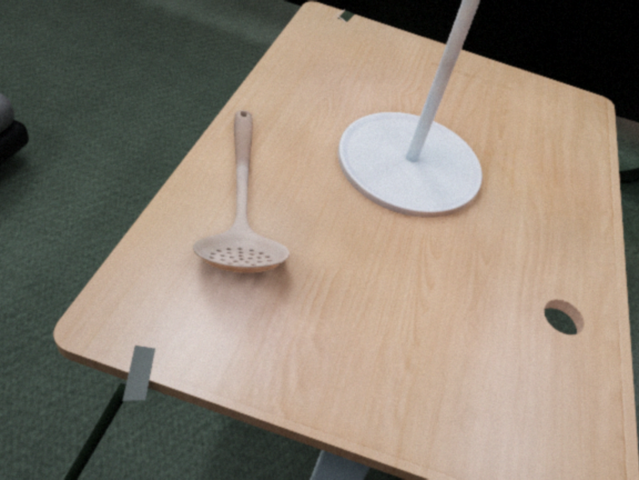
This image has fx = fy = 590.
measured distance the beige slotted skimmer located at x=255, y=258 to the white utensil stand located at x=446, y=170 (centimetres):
32.7
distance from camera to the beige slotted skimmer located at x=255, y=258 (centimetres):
66.2
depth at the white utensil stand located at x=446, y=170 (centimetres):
83.3
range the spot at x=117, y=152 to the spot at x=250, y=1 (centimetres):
96.8
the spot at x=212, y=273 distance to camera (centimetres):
66.4
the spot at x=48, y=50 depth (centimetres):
186.5
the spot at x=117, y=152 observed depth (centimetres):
162.0
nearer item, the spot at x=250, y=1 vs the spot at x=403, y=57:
spot at x=403, y=57
